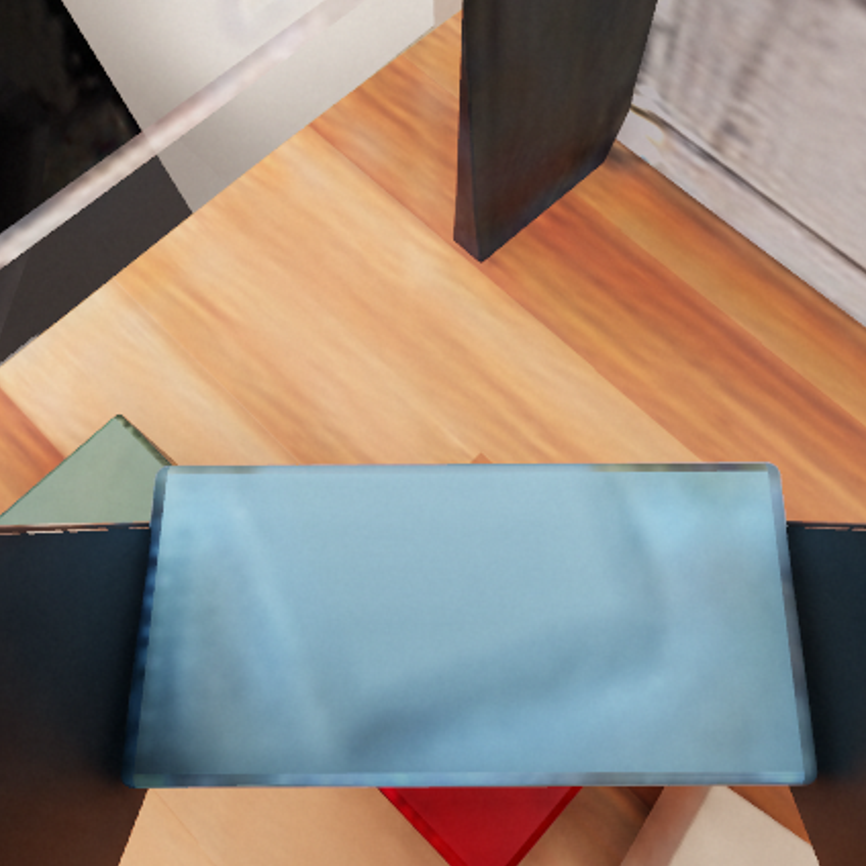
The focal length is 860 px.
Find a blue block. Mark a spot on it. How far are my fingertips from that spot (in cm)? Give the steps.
Where the fingertips would meet: pixel (459, 557), depth: about 9.6 cm
Blue block: pixel (385, 619), depth: about 7.7 cm
Forward = object depth - fingertip depth = 7.7 - 9.6 = -1.9 cm
Right of the fingertips: about -0.6 cm
Down from the fingertips: about 0.2 cm
Distance = sqrt(forward^2 + right^2 + down^2) = sqrt((-1.9)^2 + (-0.6)^2 + 0.2^2) = 2.0 cm
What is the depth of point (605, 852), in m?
0.154
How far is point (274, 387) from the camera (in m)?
0.184
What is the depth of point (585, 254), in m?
0.195
